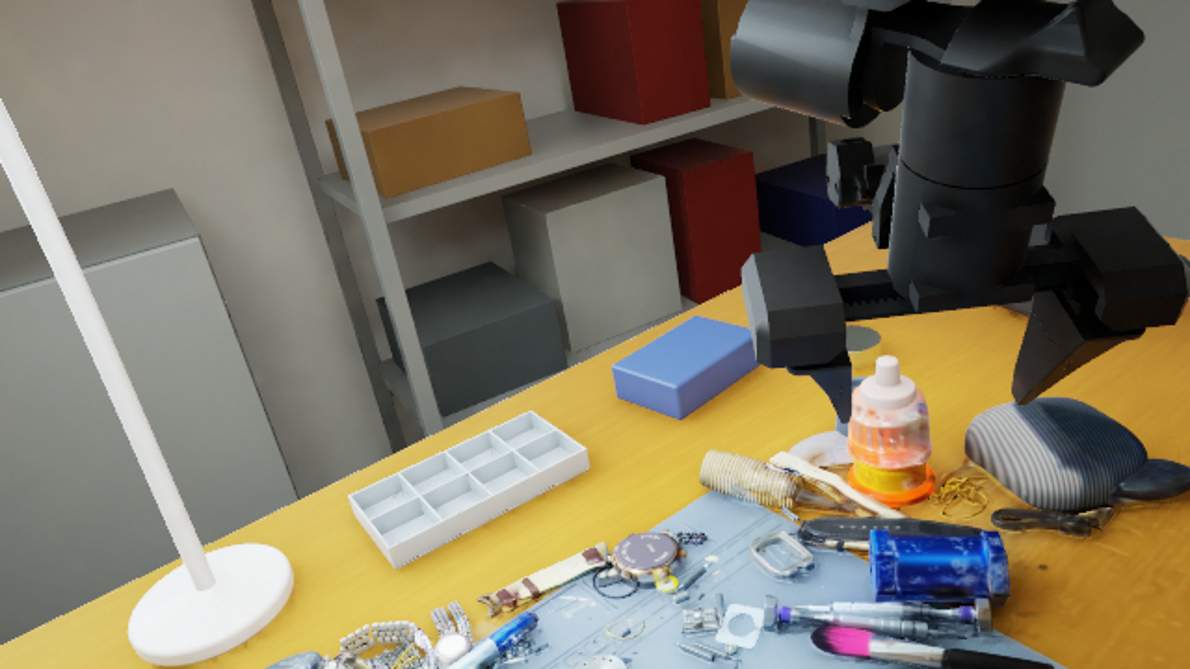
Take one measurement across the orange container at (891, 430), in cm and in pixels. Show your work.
Actual span ~ 5.2 cm
Edges: (848, 433), (929, 429)
Span in the image = sqrt((929 - 848)**2 + (433 - 429)**2) = 81 px
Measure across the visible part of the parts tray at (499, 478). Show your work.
Actual span ~ 17.7 cm
Edges: (368, 535), (564, 433)
Span in the image = sqrt((564 - 368)**2 + (535 - 433)**2) = 221 px
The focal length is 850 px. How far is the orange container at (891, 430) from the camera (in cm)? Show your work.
Depth = focal length * actual span / span in the image = 850 * 5.2 / 81 = 54.6 cm
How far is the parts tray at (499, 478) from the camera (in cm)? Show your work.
Depth = focal length * actual span / span in the image = 850 * 17.7 / 221 = 68.1 cm
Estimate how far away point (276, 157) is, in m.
1.653
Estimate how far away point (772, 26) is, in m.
0.358
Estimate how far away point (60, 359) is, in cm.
114.8
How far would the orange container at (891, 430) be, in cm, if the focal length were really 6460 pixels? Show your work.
Depth = focal length * actual span / span in the image = 6460 * 5.2 / 81 = 414.7 cm
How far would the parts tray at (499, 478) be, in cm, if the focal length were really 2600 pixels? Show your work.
Depth = focal length * actual span / span in the image = 2600 * 17.7 / 221 = 208.2 cm
